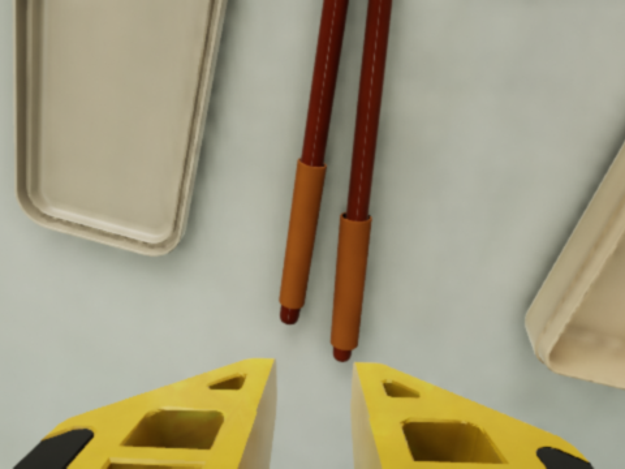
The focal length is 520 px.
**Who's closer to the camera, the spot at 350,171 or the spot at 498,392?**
spot at 350,171

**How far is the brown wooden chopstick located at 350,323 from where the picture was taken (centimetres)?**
18.1

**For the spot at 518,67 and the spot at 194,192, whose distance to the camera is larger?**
spot at 194,192

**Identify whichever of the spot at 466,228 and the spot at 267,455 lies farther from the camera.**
spot at 466,228

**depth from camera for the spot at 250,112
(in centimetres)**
15.5

